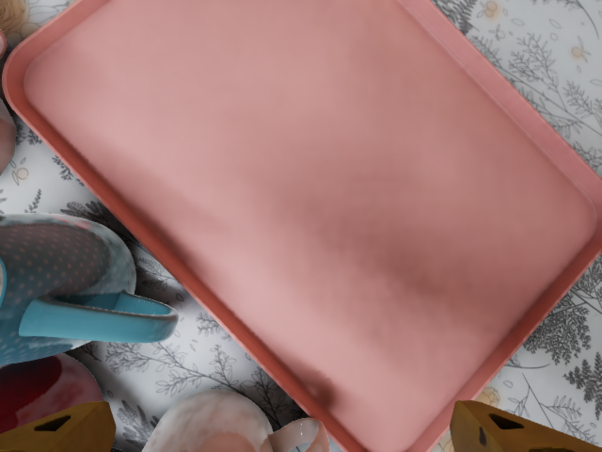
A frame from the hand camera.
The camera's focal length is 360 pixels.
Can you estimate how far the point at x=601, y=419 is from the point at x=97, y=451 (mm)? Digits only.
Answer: 334
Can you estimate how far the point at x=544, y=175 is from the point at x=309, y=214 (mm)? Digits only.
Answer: 183
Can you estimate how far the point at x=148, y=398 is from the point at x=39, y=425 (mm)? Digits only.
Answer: 170
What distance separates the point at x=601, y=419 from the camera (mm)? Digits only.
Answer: 267
